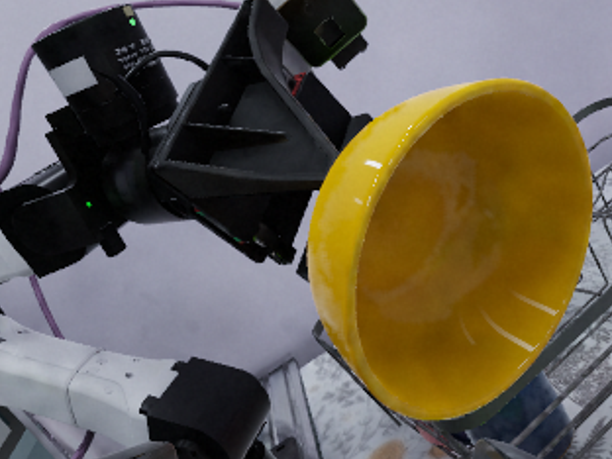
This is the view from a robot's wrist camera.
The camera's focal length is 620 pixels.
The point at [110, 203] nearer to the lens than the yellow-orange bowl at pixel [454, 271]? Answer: no
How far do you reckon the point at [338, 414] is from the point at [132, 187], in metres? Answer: It's about 0.372 metres.
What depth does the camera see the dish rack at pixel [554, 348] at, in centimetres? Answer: About 33.9 centimetres from the camera.
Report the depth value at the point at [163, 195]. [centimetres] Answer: It's about 34.1 centimetres away.
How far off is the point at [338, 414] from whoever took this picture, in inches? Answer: 24.9 inches from the camera.
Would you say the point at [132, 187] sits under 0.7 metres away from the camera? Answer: yes
